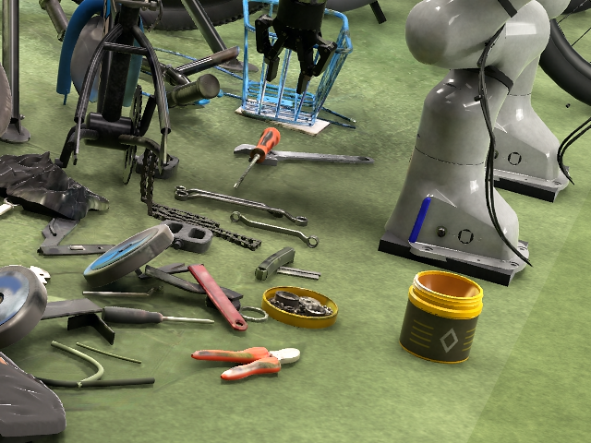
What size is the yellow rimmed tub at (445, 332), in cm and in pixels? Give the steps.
Real size ≈ 9.6 cm
Edges: (406, 308), (476, 326)
Apparent size = √((476 − 406)² + (326 − 308)²) = 72 px
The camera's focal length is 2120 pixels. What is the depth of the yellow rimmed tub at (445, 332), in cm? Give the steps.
Distance = focal length × real size ÷ apparent size = 2120 × 9.6 ÷ 72 = 282.7 cm
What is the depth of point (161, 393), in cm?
256.1
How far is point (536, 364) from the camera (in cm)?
288.3
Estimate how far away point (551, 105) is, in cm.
415.3
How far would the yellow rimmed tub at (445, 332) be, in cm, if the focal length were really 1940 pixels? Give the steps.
Distance = focal length × real size ÷ apparent size = 1940 × 9.6 ÷ 72 = 258.7 cm
